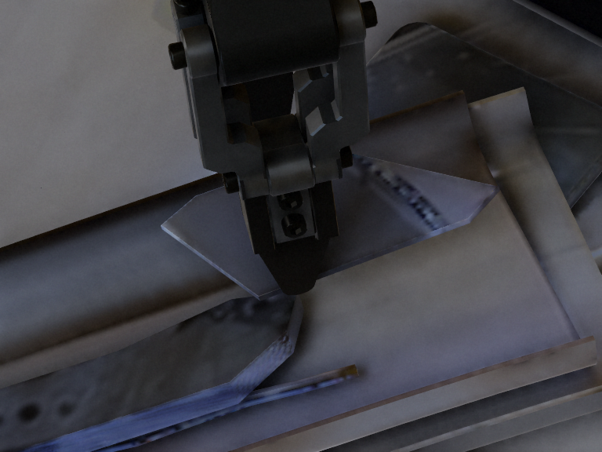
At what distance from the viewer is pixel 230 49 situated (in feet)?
1.55

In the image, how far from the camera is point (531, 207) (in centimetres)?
63.1

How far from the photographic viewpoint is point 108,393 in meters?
0.60

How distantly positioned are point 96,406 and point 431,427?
8.5 centimetres

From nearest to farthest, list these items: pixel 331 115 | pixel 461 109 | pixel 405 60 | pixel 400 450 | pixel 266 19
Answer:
pixel 266 19 < pixel 331 115 < pixel 400 450 < pixel 461 109 < pixel 405 60

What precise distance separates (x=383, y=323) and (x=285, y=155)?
0.11 meters

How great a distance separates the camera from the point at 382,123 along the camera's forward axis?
0.62 metres

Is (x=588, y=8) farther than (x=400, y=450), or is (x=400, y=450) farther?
(x=588, y=8)

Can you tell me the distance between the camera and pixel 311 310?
0.62 metres

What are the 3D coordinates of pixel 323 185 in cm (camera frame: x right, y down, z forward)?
(0.5, -0.9, 53.4)

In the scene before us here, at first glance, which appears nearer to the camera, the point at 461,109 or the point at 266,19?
the point at 266,19

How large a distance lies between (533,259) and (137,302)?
0.10m

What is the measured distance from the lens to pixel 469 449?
1.928ft

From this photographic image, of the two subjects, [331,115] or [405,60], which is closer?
[331,115]

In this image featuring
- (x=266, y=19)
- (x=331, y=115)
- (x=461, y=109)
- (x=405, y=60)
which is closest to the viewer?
(x=266, y=19)

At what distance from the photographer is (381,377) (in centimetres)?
60.9

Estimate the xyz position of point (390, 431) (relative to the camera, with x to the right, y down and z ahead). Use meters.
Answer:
(0.023, 0.052, 0.601)

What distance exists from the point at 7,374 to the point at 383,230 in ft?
0.37

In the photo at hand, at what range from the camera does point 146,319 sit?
629mm

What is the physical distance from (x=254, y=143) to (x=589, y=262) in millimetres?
146

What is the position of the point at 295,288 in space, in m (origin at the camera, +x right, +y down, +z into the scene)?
(-0.001, 0.015, 0.579)

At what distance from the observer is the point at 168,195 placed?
62.0cm
